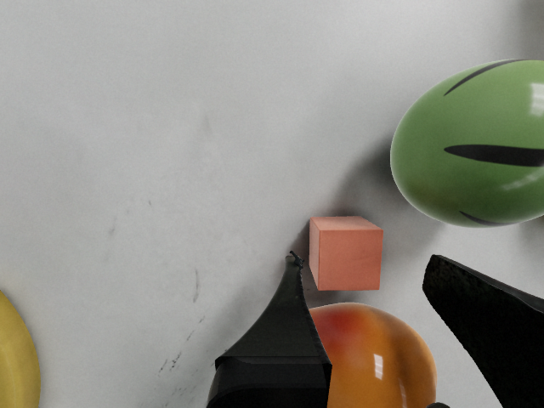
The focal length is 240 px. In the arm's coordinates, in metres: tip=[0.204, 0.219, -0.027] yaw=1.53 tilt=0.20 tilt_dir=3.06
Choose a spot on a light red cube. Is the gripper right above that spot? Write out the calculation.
Light red cube: pixel (345, 251)
Spot straight below the gripper: (354, 261)
Offset right in the image ≈ -0.005 m
Offset up in the image ≈ 0.006 m
Image right, in the arm's axes = (cos(yaw), sin(yaw)) = (cos(1.53), sin(1.53)) = (0.041, 0.999)
Image up, in the arm's axes = (-sin(yaw), cos(yaw)) = (-0.999, 0.041)
Move = offset right × image right + offset up × image up = -0.005 × (0.041, 0.999) + 0.006 × (-0.999, 0.041) = (-0.006, -0.005) m
Target = tip + move = (0.204, 0.219) + (-0.006, -0.005) = (0.198, 0.214) m
Distance to move = √((-0.006)² + (-0.005)²) = 0.008 m
Lined up (within 0.02 m)? 0.008 < 0.02, so yes
